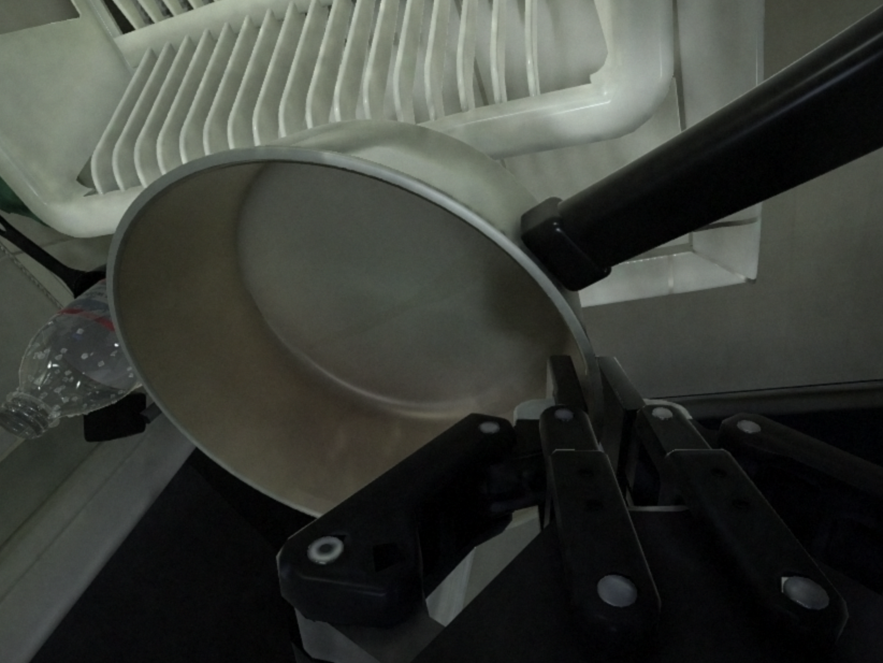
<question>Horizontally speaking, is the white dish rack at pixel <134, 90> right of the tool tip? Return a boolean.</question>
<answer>False</answer>
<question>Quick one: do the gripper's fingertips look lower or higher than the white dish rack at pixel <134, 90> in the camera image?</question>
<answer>Lower.</answer>
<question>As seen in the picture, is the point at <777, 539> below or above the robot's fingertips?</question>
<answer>Below.</answer>
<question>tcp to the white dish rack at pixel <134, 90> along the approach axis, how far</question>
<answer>Approx. 18.6 centimetres.</answer>
